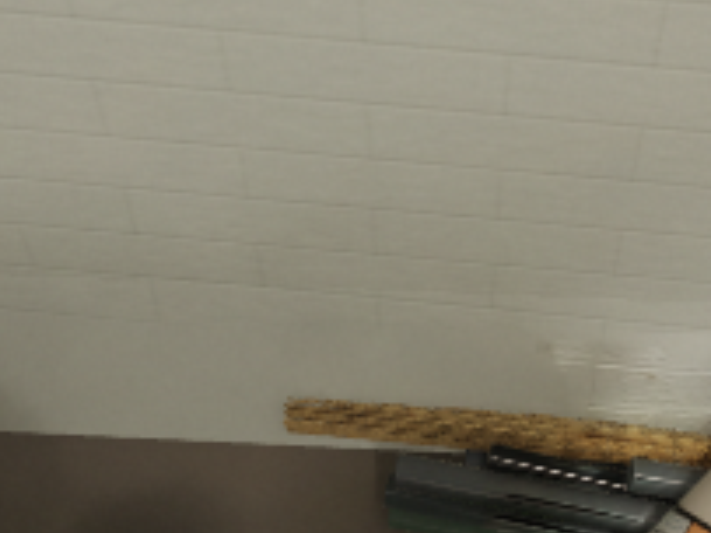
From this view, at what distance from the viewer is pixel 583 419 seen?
1.629m

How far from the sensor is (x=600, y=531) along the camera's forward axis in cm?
160.2

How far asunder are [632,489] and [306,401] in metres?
0.348

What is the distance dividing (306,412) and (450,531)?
19.5 centimetres

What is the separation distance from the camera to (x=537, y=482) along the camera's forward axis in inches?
63.21

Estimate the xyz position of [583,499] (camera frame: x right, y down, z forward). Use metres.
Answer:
(0.233, 0.238, 1.592)

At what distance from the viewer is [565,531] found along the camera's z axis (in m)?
1.606

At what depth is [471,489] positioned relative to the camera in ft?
5.258

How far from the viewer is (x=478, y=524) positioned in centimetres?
162.5

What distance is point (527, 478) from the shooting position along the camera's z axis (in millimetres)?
1610

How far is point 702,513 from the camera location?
4.957 ft

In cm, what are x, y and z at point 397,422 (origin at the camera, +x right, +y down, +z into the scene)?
(4.4, 16.3, 162.8)
